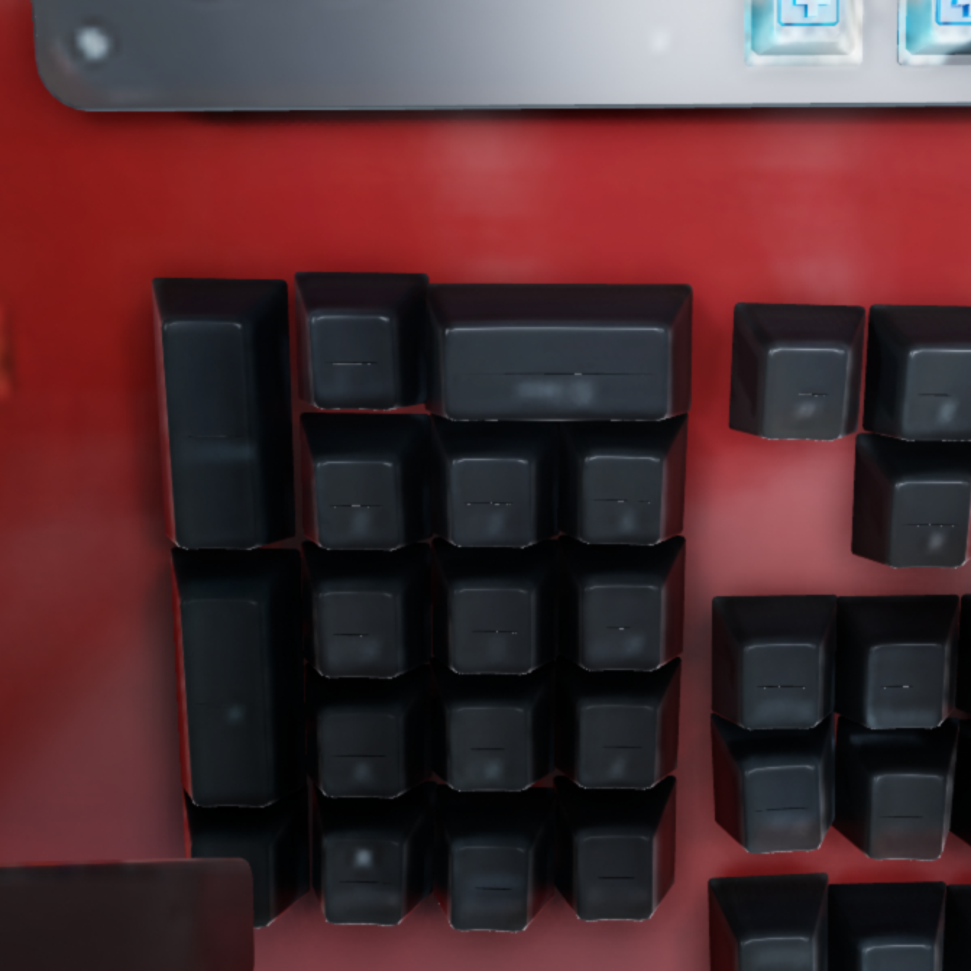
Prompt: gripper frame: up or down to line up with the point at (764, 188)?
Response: up

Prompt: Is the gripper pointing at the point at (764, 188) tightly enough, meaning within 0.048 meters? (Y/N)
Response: N

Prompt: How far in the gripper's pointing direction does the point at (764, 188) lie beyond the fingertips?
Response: 9.9 centimeters

